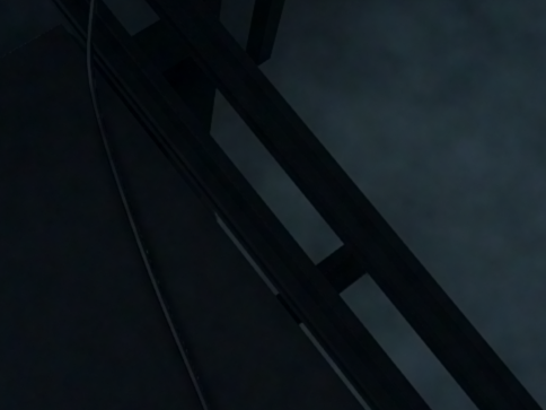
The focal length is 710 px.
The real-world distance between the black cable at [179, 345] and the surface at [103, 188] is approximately 147 mm.
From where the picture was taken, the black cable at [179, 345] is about 543 mm away.
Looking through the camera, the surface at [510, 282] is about 1419 mm away.
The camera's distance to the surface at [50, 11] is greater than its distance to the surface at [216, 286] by 914 mm.
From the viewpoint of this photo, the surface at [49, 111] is 605 mm away.
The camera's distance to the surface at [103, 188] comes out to 587 mm.
